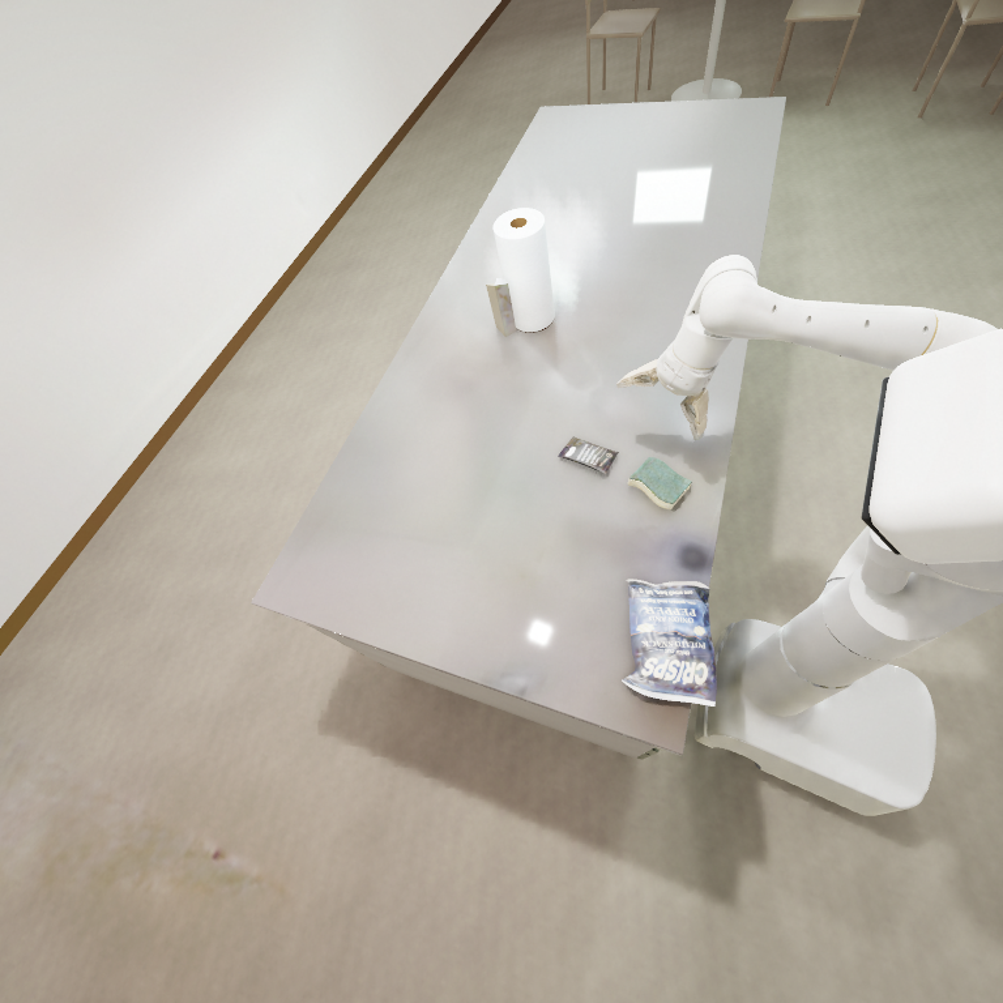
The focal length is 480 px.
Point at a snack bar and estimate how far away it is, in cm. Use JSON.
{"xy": [572, 451], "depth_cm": 110.7}
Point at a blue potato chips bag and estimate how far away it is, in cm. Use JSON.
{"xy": [670, 651], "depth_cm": 83.6}
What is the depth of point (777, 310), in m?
0.67
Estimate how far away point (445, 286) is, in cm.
151.1
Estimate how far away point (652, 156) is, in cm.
167.7
